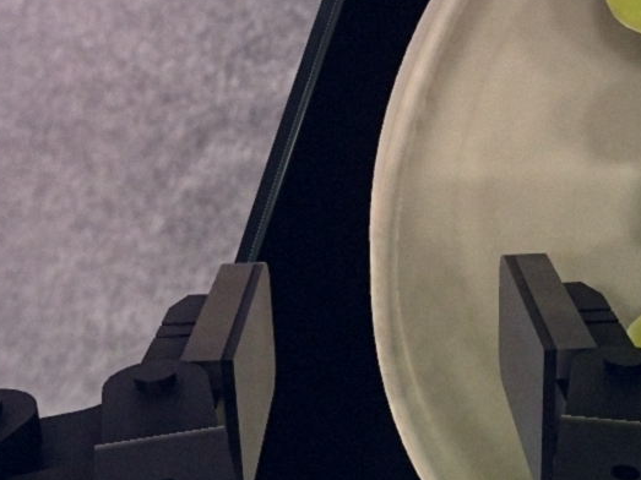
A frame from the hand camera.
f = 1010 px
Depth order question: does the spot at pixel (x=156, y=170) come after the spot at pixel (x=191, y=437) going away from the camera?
Yes

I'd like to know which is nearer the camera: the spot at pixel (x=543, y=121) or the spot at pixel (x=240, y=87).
The spot at pixel (x=543, y=121) and the spot at pixel (x=240, y=87) differ in depth, and the closer of them is the spot at pixel (x=543, y=121).

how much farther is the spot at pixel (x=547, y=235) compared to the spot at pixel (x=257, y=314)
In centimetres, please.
Taking the spot at pixel (x=257, y=314) as the reference, the spot at pixel (x=547, y=235) is farther away by 8 centimeters.

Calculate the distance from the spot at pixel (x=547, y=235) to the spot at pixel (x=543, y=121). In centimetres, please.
The Euclidean distance from the spot at pixel (x=547, y=235) to the spot at pixel (x=543, y=121) measures 3 centimeters.

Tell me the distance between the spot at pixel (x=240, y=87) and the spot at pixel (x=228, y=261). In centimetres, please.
The straight-line distance between the spot at pixel (x=240, y=87) and the spot at pixel (x=228, y=261) is 11 centimeters.

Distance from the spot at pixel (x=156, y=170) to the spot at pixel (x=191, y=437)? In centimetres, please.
The estimated distance from the spot at pixel (x=156, y=170) to the spot at pixel (x=191, y=437) is 50 centimeters.

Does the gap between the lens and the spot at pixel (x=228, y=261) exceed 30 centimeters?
Yes

